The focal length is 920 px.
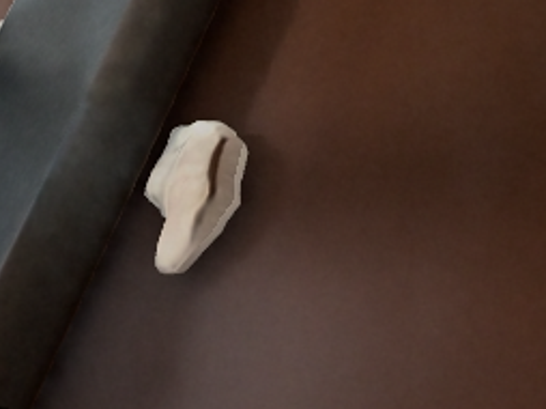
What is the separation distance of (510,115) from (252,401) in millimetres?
82

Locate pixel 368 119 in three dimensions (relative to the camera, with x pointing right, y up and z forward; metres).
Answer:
(0.022, 0.020, 0.217)

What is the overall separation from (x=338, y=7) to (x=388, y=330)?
99 mm

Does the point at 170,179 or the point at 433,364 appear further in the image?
the point at 170,179

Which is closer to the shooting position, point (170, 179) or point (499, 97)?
point (499, 97)

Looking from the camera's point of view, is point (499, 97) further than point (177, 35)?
No

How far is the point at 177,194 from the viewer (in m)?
0.234

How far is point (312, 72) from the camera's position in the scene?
239 millimetres

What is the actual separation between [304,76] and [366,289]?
72mm

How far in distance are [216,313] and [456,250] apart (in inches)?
2.60

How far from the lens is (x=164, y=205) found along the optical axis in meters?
0.239

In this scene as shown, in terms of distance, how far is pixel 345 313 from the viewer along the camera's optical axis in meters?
0.193

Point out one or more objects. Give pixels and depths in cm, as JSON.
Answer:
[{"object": "dark grey box", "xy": [37, 145], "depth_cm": 26.3}, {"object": "crumpled white tissue", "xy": [200, 175], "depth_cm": 23.3}]

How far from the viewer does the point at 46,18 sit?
30.1 cm

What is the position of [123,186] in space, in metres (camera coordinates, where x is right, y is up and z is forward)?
(-0.042, 0.005, 0.260)

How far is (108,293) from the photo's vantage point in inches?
10.04

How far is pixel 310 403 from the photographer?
18.8 cm

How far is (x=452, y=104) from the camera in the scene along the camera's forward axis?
0.659ft
